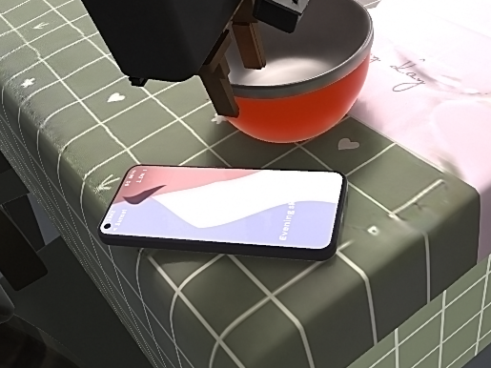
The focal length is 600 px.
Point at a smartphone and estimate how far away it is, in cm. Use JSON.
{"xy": [203, 214], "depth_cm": 38.6}
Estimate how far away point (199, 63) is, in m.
0.287
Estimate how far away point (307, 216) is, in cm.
36.9
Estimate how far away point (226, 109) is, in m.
0.365
